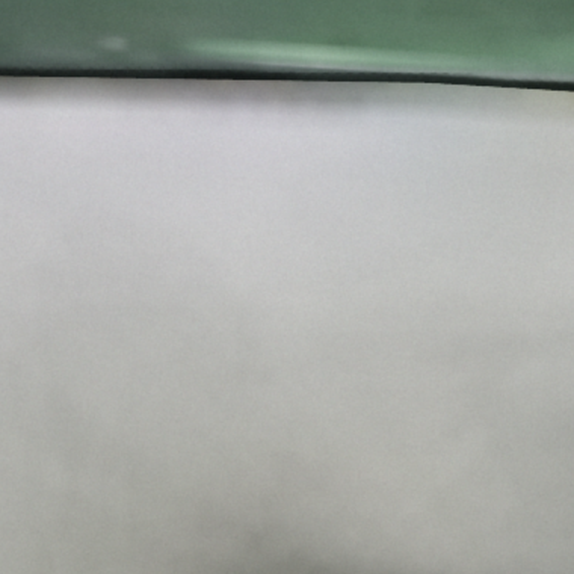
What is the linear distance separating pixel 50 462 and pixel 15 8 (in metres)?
0.039

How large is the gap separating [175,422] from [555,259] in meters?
0.036

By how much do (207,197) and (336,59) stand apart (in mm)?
15

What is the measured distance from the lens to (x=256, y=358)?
0.107 m

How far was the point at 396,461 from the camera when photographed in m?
0.110

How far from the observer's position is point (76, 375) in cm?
10.9

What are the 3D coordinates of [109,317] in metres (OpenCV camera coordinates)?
(-0.015, 0.003, 0.107)

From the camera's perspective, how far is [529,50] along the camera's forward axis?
0.100 metres

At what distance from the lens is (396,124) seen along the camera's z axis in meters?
0.100

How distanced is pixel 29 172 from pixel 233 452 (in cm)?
3.0

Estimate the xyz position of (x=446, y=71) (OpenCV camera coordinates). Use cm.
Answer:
(1.3, -1.7, 10.1)

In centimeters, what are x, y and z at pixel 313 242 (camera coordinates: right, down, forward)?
(0.2, -0.4, 10.4)

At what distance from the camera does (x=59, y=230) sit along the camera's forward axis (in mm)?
104

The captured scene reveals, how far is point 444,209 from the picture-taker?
0.336ft

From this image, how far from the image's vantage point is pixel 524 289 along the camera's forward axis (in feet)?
0.343

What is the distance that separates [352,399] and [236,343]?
0.45 inches

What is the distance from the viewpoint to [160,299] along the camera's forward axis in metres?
0.106

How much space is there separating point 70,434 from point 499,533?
0.130 ft
